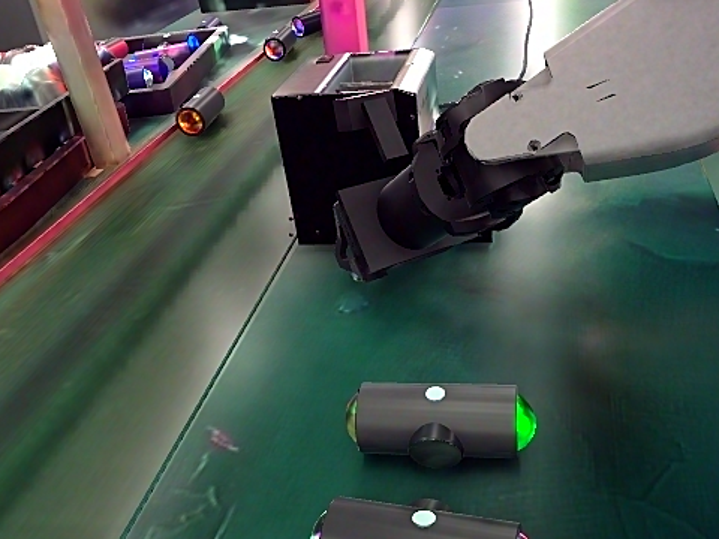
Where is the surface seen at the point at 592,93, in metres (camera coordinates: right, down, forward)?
(0.125, -0.095, 0.396)

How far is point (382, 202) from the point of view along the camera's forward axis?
21.26 inches

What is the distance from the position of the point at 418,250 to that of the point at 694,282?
227mm

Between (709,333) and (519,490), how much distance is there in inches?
8.11

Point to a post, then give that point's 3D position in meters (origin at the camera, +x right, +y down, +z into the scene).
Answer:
(113, 139), at (-0.323, -0.170, 0.965)

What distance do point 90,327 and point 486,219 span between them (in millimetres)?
365

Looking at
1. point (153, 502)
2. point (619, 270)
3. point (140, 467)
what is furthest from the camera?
point (619, 270)

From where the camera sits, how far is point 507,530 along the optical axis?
0.353m

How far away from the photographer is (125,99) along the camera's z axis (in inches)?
45.47

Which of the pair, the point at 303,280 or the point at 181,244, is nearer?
the point at 303,280

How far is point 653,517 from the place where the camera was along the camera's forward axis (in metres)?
0.401

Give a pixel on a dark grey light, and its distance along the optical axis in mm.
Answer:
(457,413), 433 mm

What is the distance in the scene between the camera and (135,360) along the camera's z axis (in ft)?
1.952

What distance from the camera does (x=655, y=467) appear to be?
1.411 feet

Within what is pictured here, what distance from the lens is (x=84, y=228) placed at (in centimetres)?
83.3

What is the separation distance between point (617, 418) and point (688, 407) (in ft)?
0.149

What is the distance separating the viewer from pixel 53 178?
89.4 cm

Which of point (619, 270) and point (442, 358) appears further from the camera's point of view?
point (619, 270)

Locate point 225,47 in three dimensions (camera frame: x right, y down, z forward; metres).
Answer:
(-0.271, -0.449, 1.487)
